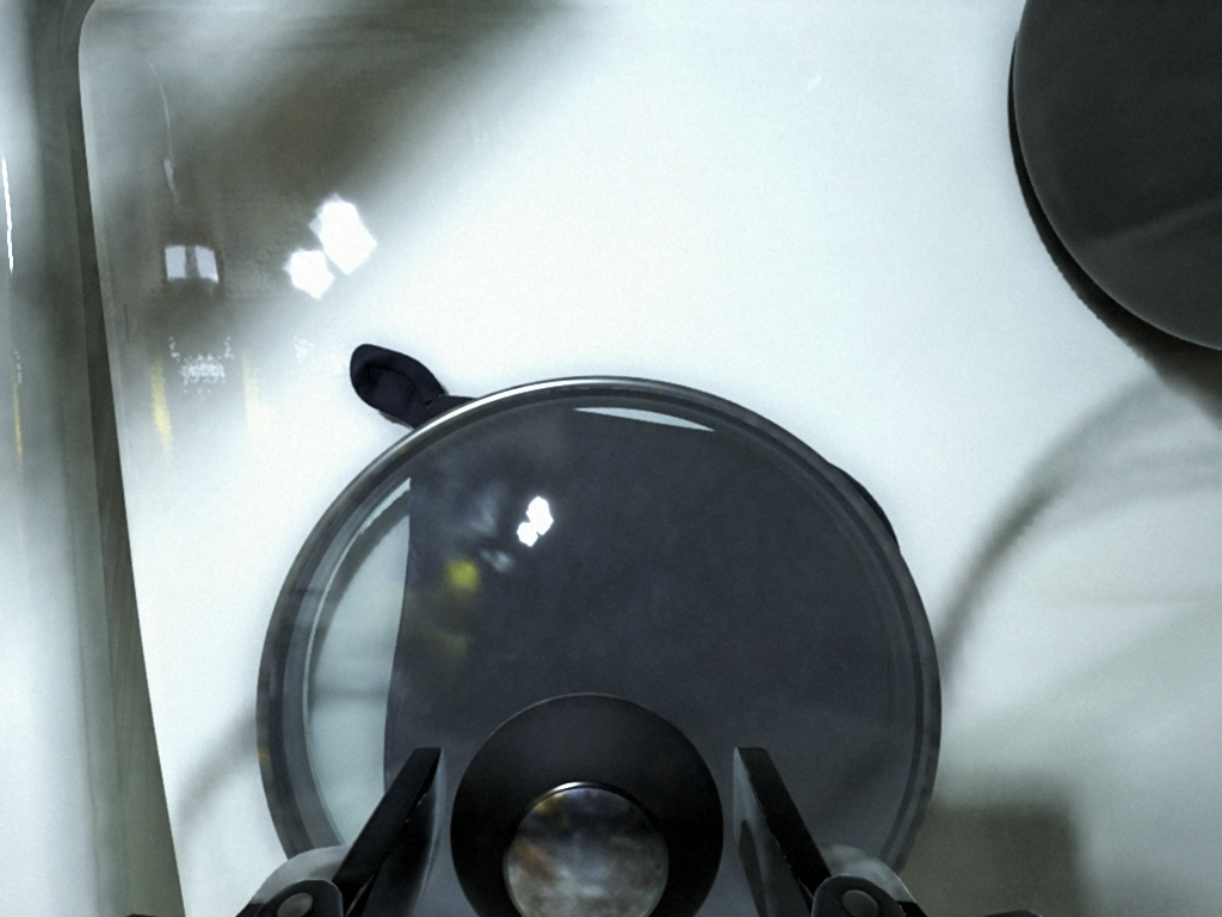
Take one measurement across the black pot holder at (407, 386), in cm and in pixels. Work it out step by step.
Physical size ≈ 1.8 cm
Edge pixels: (393, 416), (420, 361)
Size in the image = √((420 - 393)² + (416 - 361)²) = 61 px
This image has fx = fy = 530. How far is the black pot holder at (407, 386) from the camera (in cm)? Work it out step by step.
Distance from the camera = focal length · physical size / size in the image = 530 · 1.8 / 61 = 15.6 cm
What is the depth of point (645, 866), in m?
0.096
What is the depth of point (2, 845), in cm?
14.0
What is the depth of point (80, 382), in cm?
15.5
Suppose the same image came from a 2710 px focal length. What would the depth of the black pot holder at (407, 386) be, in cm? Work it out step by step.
Distance from the camera = focal length · physical size / size in the image = 2710 · 1.8 / 61 = 80.0 cm
